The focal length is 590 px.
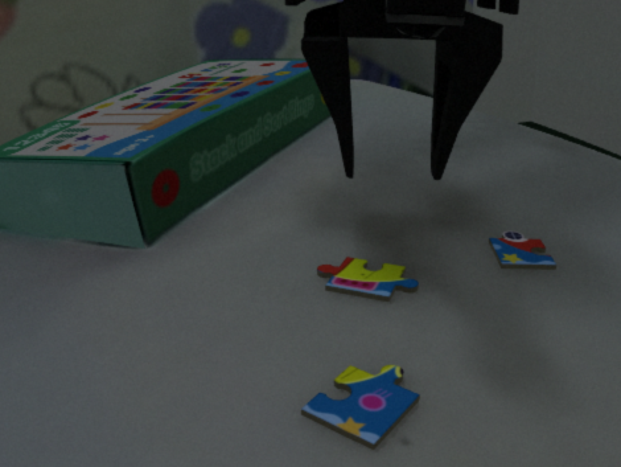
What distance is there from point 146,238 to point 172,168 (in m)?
0.043

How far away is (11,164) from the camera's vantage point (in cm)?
31.4

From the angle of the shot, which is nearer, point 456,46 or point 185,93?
point 456,46

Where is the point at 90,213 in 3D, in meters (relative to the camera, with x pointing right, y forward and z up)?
(-0.119, 0.306, 0.013)

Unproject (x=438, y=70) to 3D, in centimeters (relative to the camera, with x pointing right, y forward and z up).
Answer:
(6.6, 29.7, 8.6)

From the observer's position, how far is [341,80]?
25.7 cm

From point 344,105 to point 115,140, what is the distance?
0.462 ft

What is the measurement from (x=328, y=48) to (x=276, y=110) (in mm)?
189

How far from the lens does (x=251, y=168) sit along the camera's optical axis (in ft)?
1.330

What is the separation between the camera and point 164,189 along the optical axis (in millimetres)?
314

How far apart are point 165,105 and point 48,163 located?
0.389ft

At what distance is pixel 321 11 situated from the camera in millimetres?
287

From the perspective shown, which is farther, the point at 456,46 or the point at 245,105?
the point at 245,105

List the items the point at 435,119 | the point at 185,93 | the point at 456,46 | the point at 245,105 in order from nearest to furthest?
1. the point at 456,46
2. the point at 435,119
3. the point at 245,105
4. the point at 185,93

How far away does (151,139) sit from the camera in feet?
1.055

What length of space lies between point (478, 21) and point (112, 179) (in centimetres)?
19.0

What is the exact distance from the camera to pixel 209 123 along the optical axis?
1.150ft

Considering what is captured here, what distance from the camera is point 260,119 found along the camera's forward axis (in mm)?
410

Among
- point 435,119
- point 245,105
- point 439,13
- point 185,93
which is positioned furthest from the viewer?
point 185,93

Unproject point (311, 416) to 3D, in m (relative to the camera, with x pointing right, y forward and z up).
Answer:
(0.000, 0.182, -0.058)

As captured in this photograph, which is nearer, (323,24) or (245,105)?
(323,24)

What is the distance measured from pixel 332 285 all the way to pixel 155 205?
0.113 meters

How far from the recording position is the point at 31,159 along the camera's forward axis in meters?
0.314
